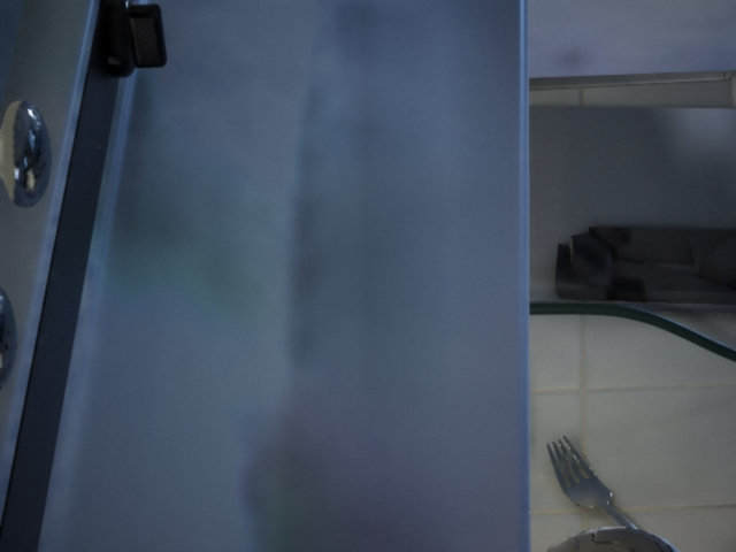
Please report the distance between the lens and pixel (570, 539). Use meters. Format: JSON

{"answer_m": 1.19}

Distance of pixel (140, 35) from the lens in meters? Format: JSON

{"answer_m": 1.00}

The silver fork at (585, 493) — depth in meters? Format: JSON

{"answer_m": 1.84}

